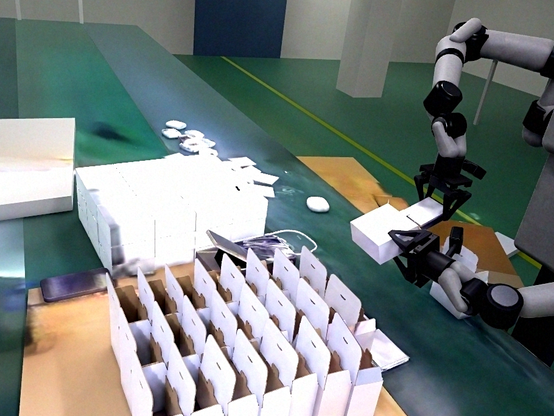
### Between the empty box at 271,414 and the surface at 380,240, which is nearer the lens? Format: JSON
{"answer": "empty box at 271,414"}

### Measure the surface at 177,153 to the empty box at 271,414, straight line. Answer in centimetres. No need to be exact. Format: JSON
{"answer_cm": 128}

### Using depth, how far is the surface at 35,399 from the surface at 468,51 in centimetres? No need to be exact. Format: JSON
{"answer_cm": 119}

### distance camera the surface at 177,153
Answer in centimetres. No need to be exact. Format: JSON
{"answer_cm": 185}

### How far is the surface at 180,96 from where the picture was taken in centimetres? No need to be exact. Format: JSON
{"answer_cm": 257}

### Is it the case that the surface at 35,399 lies farther from the camera than the surface at 453,83? Format: JSON
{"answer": false}

### Is the gap between the camera and the surface at 518,365 smaller than 140 centimeters? Format: JSON
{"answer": true}

### Report the depth value at the surface at 468,51. Answer in centimetres. No need to be exact. Format: JSON
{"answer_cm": 121}

